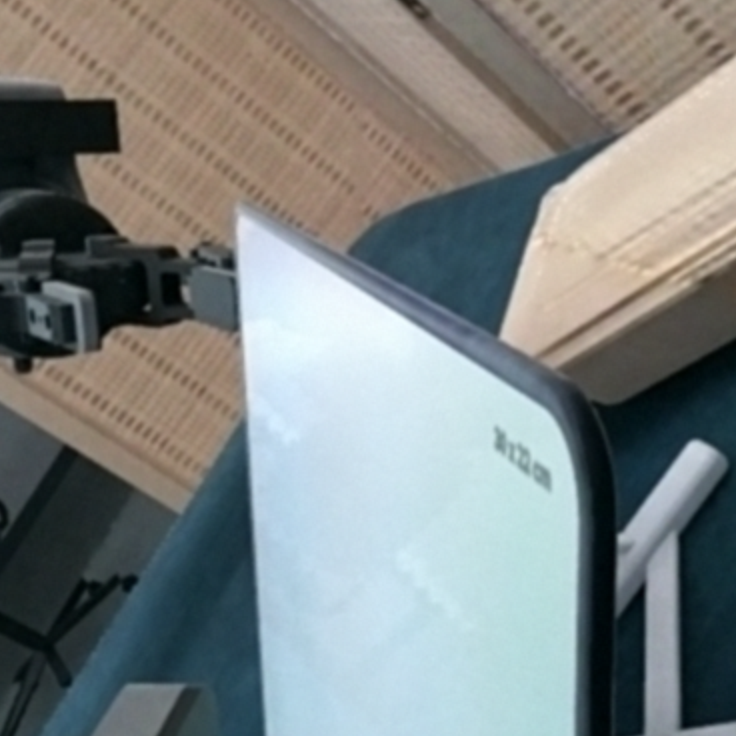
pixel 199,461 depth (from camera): 124 centimetres
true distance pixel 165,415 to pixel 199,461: 6 centimetres
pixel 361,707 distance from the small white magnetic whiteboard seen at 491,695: 10 centimetres
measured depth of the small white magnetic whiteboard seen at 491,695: 18 centimetres
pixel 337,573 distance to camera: 29 centimetres
